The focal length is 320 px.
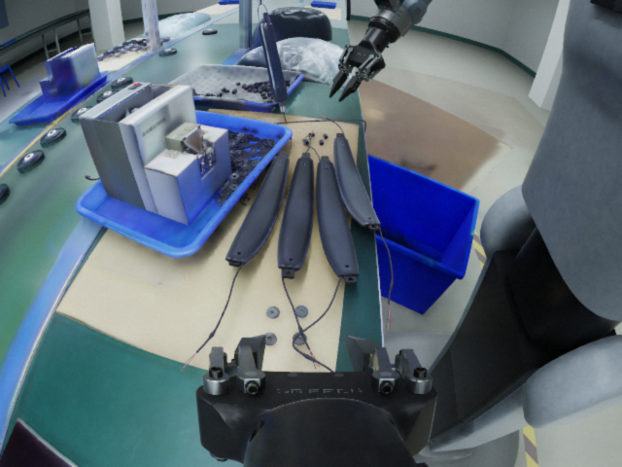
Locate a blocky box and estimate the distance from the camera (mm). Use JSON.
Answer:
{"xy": [80, 74], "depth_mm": 717}

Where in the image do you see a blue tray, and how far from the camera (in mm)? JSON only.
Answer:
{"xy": [170, 241], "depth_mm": 402}

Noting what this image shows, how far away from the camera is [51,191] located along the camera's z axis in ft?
1.54

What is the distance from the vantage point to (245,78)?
81.2 centimetres

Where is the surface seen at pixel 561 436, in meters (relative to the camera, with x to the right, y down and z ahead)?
(0.994, 0.805, 0.820)

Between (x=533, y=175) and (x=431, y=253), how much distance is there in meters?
1.27

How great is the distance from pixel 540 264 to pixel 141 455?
42.2 centimetres

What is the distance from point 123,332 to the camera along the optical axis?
12.18 inches

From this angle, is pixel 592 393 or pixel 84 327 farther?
pixel 84 327

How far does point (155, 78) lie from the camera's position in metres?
0.86

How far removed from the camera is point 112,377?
0.27 meters

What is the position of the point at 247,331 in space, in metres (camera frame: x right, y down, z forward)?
(-0.068, 0.105, 0.329)

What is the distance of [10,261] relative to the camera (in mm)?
352

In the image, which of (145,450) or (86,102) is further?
(86,102)

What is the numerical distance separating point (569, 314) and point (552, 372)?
53 millimetres

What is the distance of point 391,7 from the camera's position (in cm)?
51.2

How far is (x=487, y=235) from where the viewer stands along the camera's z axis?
361 millimetres

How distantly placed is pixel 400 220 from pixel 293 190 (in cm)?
110.9
